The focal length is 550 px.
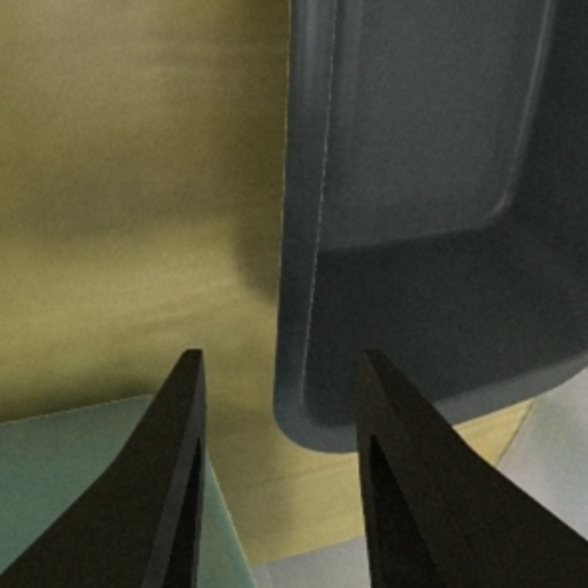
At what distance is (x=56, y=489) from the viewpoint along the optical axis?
164 mm

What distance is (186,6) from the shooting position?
0.118m

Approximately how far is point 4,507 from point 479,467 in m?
0.159

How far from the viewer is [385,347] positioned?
0.162 metres

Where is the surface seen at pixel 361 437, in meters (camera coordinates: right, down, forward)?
(0.012, 0.026, 0.096)

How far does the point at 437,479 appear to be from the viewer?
0.061 meters

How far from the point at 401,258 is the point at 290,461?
131 mm

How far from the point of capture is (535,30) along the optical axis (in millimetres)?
151

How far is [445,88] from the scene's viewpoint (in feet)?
0.504

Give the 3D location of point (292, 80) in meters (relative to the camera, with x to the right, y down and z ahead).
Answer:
(0.000, -0.032, 0.080)

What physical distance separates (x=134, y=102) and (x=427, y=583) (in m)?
0.124

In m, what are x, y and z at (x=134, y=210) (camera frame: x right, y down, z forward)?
(-0.045, -0.023, 0.151)

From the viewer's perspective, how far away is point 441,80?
15.1 centimetres

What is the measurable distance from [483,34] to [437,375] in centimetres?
10.2

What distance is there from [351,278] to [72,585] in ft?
0.463

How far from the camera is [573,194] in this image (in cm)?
16.8

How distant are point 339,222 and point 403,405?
0.348ft

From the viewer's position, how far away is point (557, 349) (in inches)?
6.69
